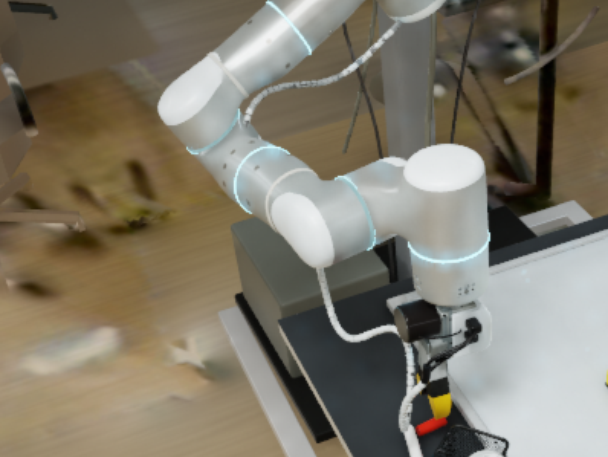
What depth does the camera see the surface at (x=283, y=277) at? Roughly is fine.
I'd estimate 2.6 m.
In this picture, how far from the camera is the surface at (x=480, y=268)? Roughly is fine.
Somewhere near 1.4 m.
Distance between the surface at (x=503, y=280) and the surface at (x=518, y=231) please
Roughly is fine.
They're about 1.3 m apart.
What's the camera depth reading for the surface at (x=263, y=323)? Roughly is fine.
Somewhere near 2.8 m.
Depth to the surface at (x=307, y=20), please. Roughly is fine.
Roughly 1.7 m.
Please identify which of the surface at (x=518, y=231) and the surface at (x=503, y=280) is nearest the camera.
The closer one is the surface at (x=503, y=280).
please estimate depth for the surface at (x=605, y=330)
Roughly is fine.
1.7 m.
